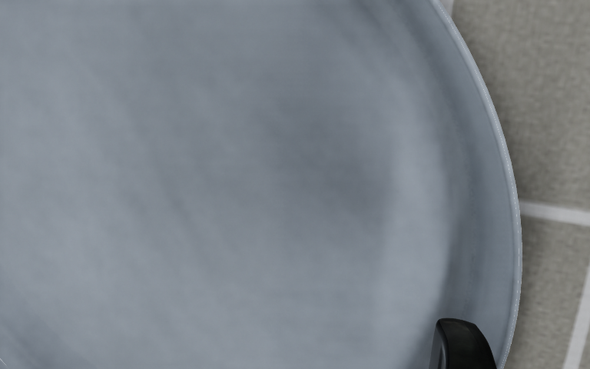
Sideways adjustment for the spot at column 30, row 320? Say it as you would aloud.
left by one hundred twenty-seven millimetres
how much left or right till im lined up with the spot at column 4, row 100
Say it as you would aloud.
left by one hundred twenty-two millimetres
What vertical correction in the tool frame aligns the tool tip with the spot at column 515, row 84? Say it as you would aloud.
up by forty-five millimetres
